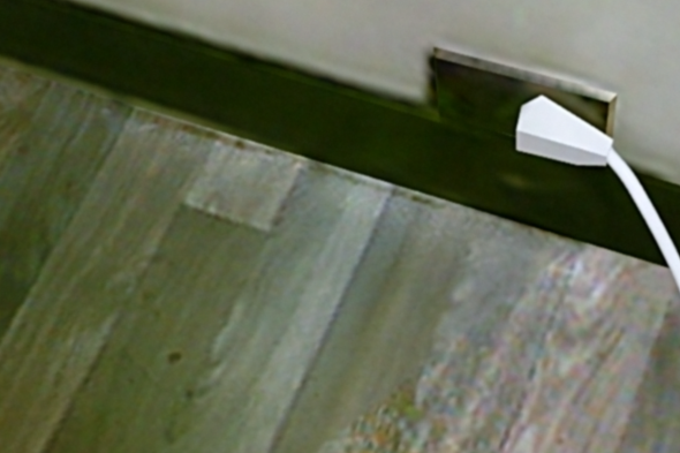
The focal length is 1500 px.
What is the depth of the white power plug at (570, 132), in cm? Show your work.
Actual size ≈ 5.6 cm
Endpoints: (518, 120), (611, 143)
Size in the image = sqrt((611 - 518)^2 + (143 - 120)^2) = 96 px
Distance from the camera = focal length * actual size / size in the image = 1500 * 5.6 / 96 = 87.5 cm
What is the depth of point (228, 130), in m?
1.060
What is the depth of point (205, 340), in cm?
98.0
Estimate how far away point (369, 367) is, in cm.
96.6
